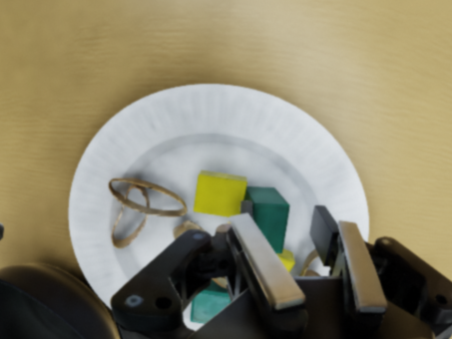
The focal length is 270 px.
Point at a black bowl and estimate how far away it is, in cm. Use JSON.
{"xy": [61, 332], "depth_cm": 25.5}
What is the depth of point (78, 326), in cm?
16.7
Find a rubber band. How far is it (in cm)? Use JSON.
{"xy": [134, 181], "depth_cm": 17.5}
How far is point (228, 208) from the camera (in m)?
0.180
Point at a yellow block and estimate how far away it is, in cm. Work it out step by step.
Location: (223, 192)
Edges: (195, 190), (244, 198)
Span in the image = √((244 - 195)² + (198 - 190)²) = 50 px
Real span ≈ 3.2 cm
Depth = focal length × real span / span in the image = 270 × 3.2 / 50 = 17.3 cm
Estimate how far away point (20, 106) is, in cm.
17.2
